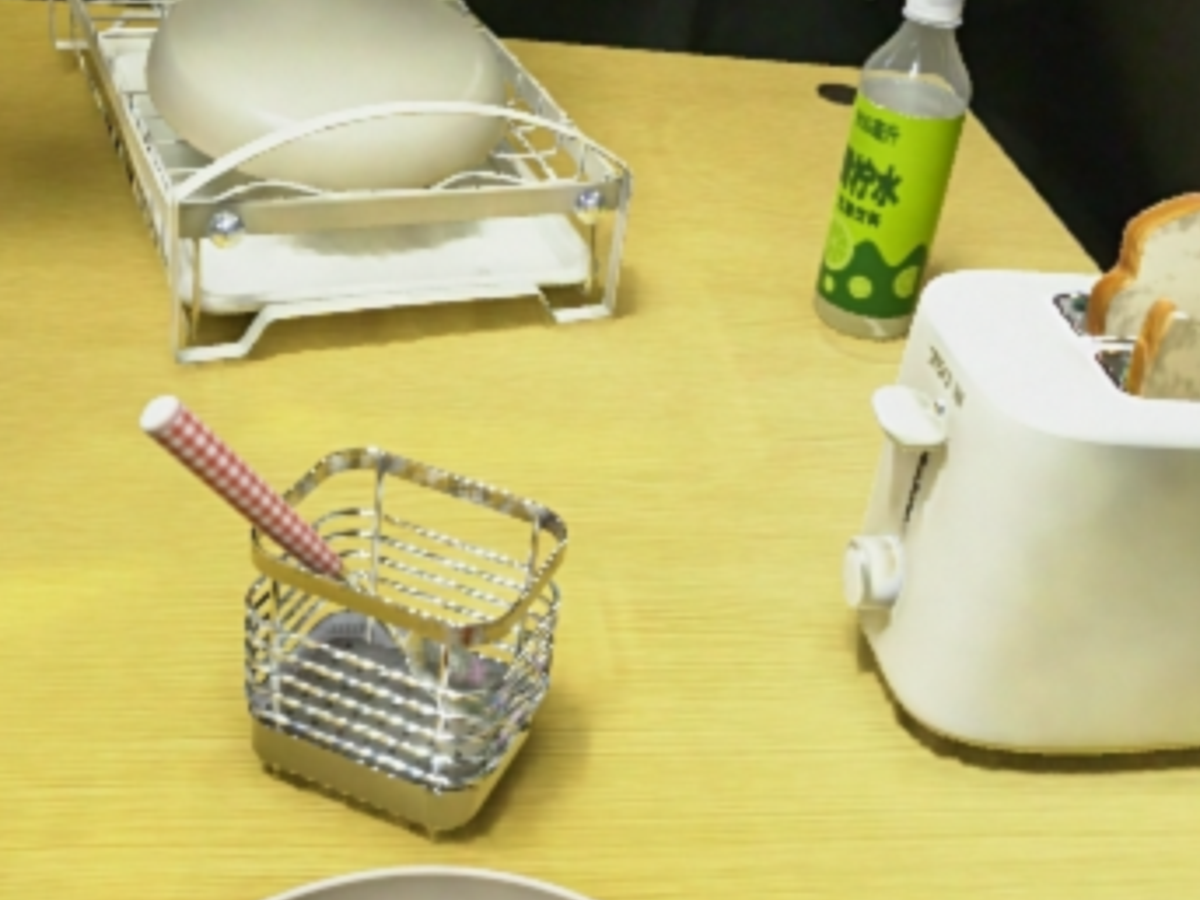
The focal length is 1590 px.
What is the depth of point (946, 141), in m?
0.90
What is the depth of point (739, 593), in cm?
72.9
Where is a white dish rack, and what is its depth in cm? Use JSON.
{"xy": [414, 208], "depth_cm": 84.6}
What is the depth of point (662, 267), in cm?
100.1
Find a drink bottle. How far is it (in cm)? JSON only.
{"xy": [897, 190], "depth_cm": 90.3}
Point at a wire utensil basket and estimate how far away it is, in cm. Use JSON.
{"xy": [341, 740], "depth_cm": 56.8}
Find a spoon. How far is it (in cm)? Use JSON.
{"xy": [169, 421], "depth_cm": 51.4}
